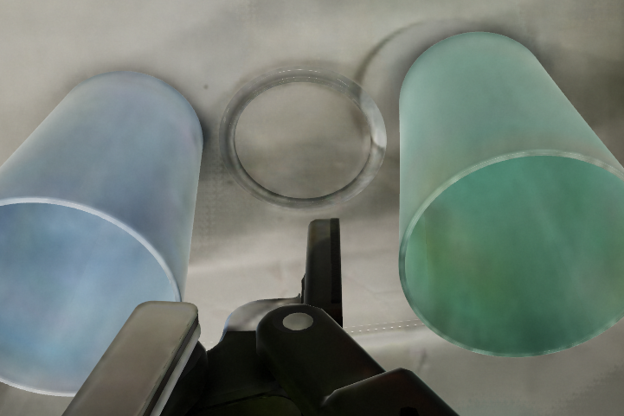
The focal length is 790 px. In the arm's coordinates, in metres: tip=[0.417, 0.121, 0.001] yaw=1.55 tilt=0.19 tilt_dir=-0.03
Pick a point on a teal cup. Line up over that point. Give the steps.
Teal cup: at (495, 257)
Spot straight below the gripper: (463, 138)
Gap right in the picture ~ 0.003 m
Gap up in the picture ~ -0.009 m
Picture right, in the arm's axes = (cos(yaw), sin(yaw)) = (cos(1.55), sin(1.55)) = (0.021, 1.000)
Picture up, in the arm's axes = (-sin(yaw), cos(yaw)) = (-1.000, 0.021)
Move = gap right * picture right + gap up * picture up = 0.003 * (0.021, 1.000) + (-0.009) * (-1.000, 0.021) = (0.009, 0.003) m
Target = tip + move = (0.417, 0.121) + (0.009, 0.003) = (0.426, 0.124) m
Distance to move = sqrt(0.009**2 + 0.003**2) = 0.009 m
Lined up to begin with (within 0.02 m)? 0.009 < 0.02, so yes
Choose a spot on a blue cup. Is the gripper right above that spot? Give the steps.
Blue cup: at (29, 242)
Spot straight below the gripper: (463, 138)
Gap right in the picture ~ -0.106 m
Gap up in the picture ~ -0.008 m
Picture right, in the arm's axes = (cos(yaw), sin(yaw)) = (cos(1.55), sin(1.55)) = (0.021, 1.000)
Picture up, in the arm's axes = (-sin(yaw), cos(yaw)) = (-1.000, 0.021)
Move = gap right * picture right + gap up * picture up = -0.106 * (0.021, 1.000) + (-0.008) * (-1.000, 0.021) = (0.006, -0.106) m
Target = tip + move = (0.417, 0.121) + (0.006, -0.106) = (0.423, 0.015) m
Distance to move = sqrt(0.006**2 + (-0.106)**2) = 0.106 m
Lined up (within 0.02 m)? 0.106 >= 0.02, so no
